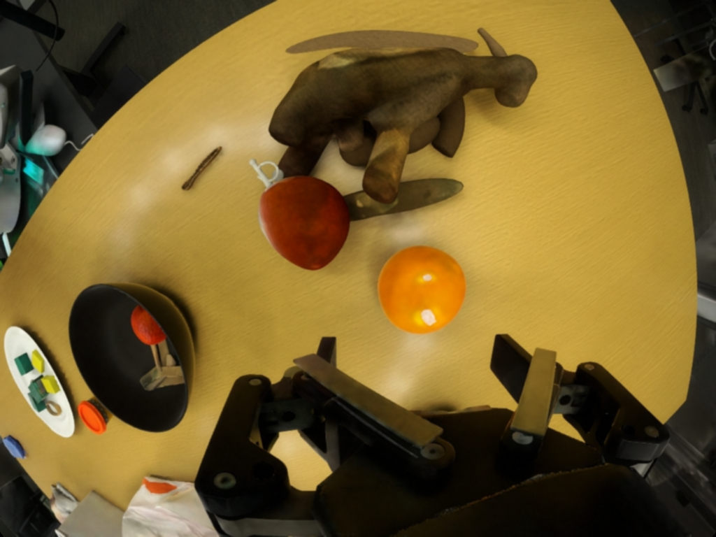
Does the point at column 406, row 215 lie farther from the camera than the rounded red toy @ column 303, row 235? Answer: yes
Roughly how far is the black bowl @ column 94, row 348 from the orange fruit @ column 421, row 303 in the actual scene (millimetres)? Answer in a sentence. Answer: The distance is about 375 millimeters.
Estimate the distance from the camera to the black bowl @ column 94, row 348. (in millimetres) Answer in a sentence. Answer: It's 265 millimeters away.
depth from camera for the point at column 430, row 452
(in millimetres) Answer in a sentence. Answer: That's 64 millimeters.
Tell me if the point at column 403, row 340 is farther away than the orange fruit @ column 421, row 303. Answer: yes
